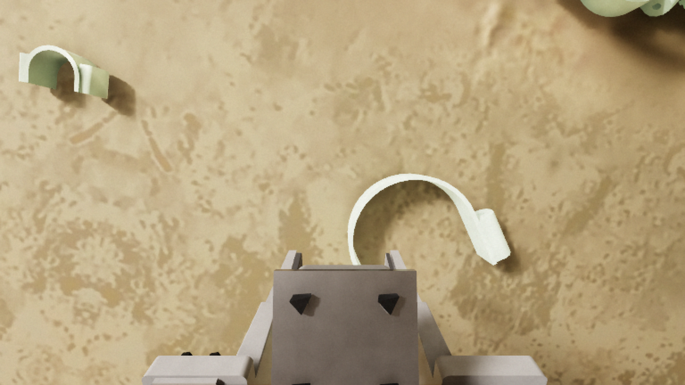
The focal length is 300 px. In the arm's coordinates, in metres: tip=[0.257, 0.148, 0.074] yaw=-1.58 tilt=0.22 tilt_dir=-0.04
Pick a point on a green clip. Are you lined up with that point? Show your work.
Green clip: at (34, 69)
Spot straight below the gripper: (342, 229)
Gap right in the picture ≈ -0.210 m
Gap up in the picture ≈ 0.116 m
Picture right, in the arm's axes = (cos(yaw), sin(yaw)) = (cos(-1.58), sin(-1.58)) = (-0.009, -1.000)
Picture up, in the arm's axes = (-sin(yaw), cos(yaw)) = (1.000, -0.009)
Move = gap right × picture right + gap up × picture up = -0.210 × (-0.009, -1.000) + 0.116 × (1.000, -0.009) = (0.118, 0.209) m
Target = tip + move = (0.257, 0.148) + (0.118, 0.209) = (0.375, 0.357) m
Length of the move = √(0.118² + 0.209²) = 0.240 m
Lined up (within 0.02 m)? 0.240 ≥ 0.02, so no
